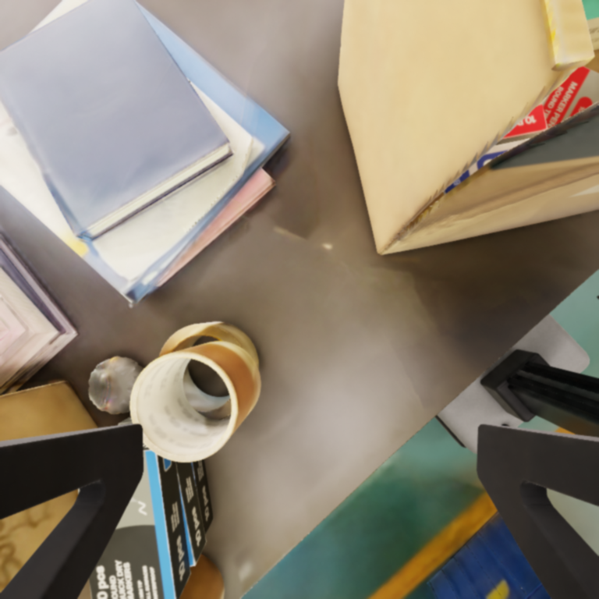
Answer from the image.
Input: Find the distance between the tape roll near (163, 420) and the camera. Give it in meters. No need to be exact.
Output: 0.25 m
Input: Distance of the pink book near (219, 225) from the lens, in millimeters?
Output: 336 mm
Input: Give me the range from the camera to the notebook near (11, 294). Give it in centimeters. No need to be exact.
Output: 31 cm
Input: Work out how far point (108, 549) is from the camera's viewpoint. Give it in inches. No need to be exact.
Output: 10 in
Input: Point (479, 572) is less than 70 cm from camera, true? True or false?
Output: False
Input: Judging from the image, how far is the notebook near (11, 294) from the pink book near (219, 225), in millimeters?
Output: 236 mm
